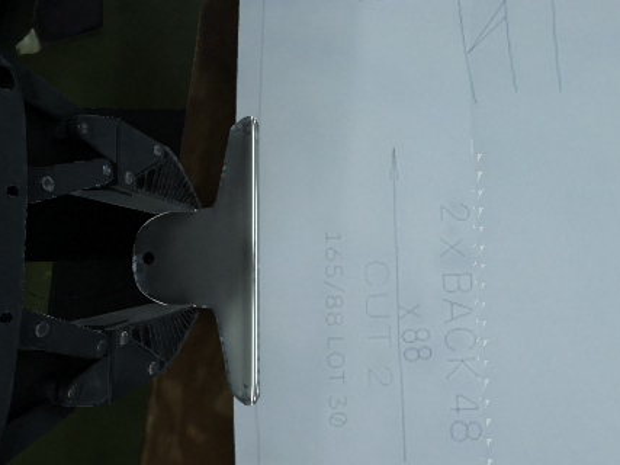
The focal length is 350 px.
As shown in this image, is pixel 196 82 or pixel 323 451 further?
pixel 196 82

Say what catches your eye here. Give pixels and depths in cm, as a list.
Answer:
- silver metal clip (196, 240): 18.1 cm

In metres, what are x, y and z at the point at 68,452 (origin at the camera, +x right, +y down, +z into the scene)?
(-0.729, 0.666, 1.078)

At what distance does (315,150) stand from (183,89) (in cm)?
108.5

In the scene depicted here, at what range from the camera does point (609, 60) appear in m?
0.19

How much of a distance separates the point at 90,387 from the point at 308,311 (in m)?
0.10

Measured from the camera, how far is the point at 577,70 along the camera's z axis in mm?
190

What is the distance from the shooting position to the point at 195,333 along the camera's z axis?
0.706 feet

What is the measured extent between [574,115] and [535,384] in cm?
14.3

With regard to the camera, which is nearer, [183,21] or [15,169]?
[15,169]

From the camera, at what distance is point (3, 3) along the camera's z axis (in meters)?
1.23

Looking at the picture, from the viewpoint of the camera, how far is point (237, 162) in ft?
0.60

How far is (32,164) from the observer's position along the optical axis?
101 millimetres

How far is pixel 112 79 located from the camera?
115.0 cm

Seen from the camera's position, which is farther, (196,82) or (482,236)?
(196,82)

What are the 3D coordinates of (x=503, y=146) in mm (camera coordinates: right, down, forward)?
(105, -47, 193)

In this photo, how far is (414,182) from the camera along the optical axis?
0.19 m

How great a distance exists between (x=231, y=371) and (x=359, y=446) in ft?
0.25
